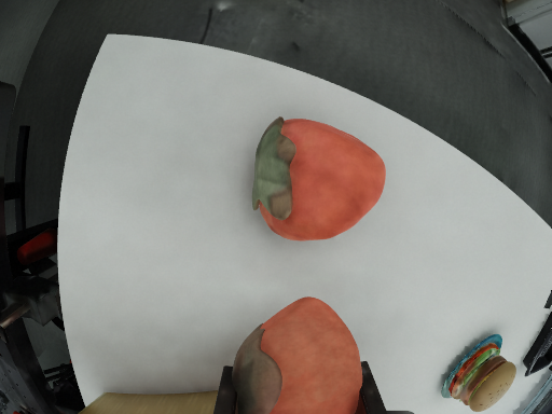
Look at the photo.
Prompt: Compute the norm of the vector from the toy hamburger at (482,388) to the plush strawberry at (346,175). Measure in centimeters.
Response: 27.0 centimeters.

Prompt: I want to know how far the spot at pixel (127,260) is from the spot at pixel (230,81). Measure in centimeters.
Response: 12.6 centimeters.

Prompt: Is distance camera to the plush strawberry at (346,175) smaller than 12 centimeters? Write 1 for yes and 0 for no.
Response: 1

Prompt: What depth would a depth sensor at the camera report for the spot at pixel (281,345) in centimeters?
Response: 7.1 centimeters.

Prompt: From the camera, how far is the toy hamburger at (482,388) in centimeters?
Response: 13.1 centimeters.

